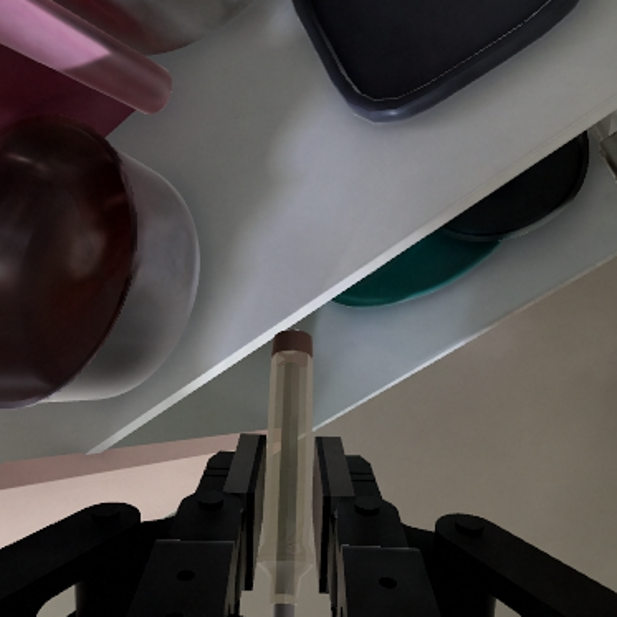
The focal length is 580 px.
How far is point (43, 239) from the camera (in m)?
0.40
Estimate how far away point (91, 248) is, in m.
0.38
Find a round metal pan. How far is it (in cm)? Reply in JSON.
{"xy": [28, 295], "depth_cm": 39.4}
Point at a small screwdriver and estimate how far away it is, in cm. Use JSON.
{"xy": [291, 417], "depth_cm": 15.8}
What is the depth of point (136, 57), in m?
0.33
